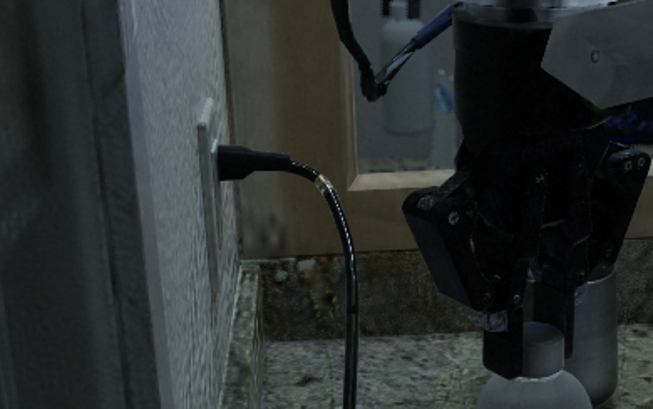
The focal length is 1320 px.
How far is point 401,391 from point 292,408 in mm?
89

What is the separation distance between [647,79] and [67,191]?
0.219m

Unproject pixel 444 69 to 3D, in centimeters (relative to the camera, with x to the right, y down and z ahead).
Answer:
(9.7, -11.1, 109.4)

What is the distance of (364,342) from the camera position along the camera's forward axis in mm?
1141

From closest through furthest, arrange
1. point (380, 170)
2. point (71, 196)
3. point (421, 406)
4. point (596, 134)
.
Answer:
point (71, 196)
point (596, 134)
point (421, 406)
point (380, 170)

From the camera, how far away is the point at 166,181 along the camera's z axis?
2.214 feet

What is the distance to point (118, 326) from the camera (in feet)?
1.646

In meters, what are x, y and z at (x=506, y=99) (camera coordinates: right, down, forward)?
(0.077, -0.045, 0.568)

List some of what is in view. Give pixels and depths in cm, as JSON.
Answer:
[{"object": "black power cord", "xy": [235, 155], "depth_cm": 86.4}]

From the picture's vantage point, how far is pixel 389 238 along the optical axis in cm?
112.2

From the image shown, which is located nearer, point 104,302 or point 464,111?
point 104,302

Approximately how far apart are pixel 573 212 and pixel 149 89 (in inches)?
8.17

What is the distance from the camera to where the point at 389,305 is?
1142 mm

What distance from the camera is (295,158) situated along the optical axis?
43.29 inches

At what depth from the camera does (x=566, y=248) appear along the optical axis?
2.042 ft

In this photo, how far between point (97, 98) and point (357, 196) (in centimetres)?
65.3

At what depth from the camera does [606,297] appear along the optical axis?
966mm

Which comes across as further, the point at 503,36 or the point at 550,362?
the point at 550,362
